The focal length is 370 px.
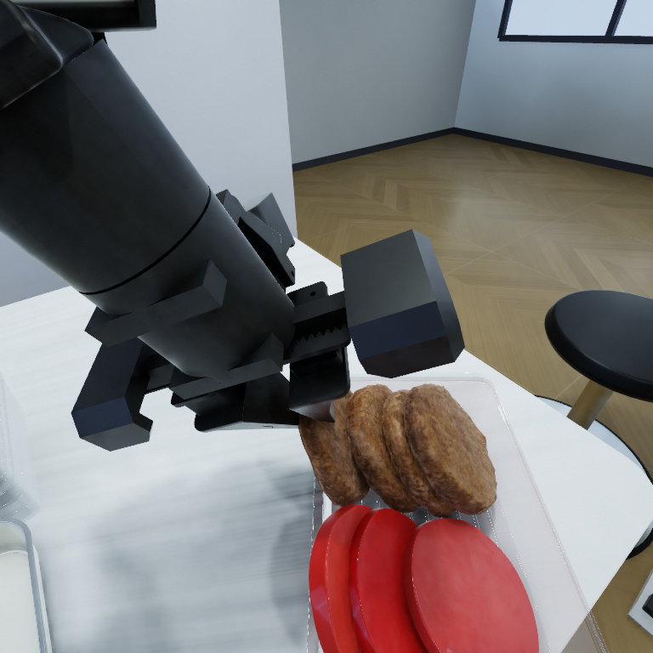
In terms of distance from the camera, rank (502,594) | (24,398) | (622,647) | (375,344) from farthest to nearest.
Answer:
(622,647), (24,398), (502,594), (375,344)

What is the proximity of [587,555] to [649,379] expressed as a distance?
66.2 centimetres

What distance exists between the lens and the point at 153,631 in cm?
22.0

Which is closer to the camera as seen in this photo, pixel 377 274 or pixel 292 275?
pixel 377 274

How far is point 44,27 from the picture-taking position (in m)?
0.079

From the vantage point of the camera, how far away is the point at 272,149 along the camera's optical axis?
0.847 meters

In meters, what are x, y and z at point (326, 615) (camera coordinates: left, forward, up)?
(0.000, 0.170, -0.132)

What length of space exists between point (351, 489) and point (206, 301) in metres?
0.156

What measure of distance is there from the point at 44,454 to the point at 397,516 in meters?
0.293

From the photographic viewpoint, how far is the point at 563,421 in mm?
327

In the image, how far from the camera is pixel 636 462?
3.824 ft

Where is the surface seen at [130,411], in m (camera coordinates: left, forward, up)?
(0.090, 0.171, -0.039)

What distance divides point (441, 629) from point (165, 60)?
843 millimetres

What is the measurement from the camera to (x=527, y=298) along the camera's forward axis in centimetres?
187.9

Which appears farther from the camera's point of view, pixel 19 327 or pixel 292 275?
pixel 19 327

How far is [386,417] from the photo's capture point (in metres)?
0.257

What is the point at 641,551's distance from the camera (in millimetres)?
979
